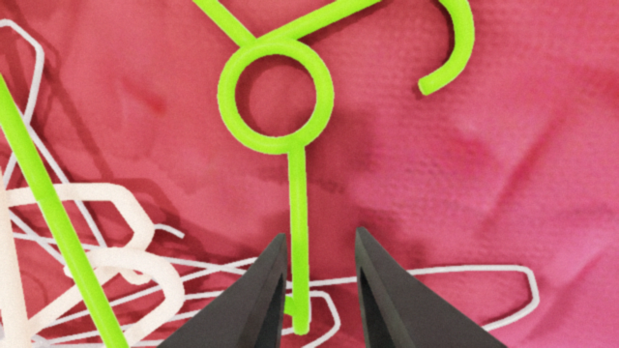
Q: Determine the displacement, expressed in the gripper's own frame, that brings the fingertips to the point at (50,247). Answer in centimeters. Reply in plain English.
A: The fingertips will meet the point at (50,247) after a gripper-frame move of 16.9 cm to the left, 5.0 cm down and 4.2 cm forward.
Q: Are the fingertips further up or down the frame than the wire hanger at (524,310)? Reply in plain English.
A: The fingertips are further up in the frame.
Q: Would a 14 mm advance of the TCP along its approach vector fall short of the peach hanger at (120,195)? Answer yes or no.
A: yes
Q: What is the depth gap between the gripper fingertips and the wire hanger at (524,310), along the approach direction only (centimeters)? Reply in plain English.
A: In the gripper's forward direction, the gap from the tips to the wire hanger at (524,310) measures 1.2 cm.
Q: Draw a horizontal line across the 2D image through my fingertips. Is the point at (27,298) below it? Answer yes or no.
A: Yes.
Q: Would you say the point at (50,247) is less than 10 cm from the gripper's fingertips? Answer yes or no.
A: no
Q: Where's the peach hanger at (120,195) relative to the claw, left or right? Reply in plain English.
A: Compared with the jaws, the peach hanger at (120,195) is off to the left.
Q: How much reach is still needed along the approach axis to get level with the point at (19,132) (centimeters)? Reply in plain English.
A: Counting only the direction the gripper points, the point at (19,132) is ahead of the jaw tips by 2.9 cm.
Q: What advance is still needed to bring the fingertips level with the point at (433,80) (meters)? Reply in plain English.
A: The point at (433,80) lies ahead of the gripper tips, along the gripper axis, by 0.041 m.
